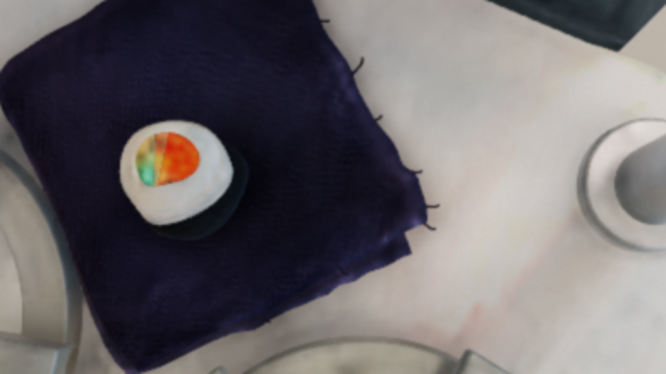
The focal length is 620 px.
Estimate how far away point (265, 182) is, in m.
0.192
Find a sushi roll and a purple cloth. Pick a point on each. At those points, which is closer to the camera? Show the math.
Sushi roll: at (189, 203), depth ≈ 16.6 cm
Purple cloth: at (273, 52), depth ≈ 19.4 cm
Comparison: 16.6 < 19.4
Answer: sushi roll
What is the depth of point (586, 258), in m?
0.191
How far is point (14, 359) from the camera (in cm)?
17.4
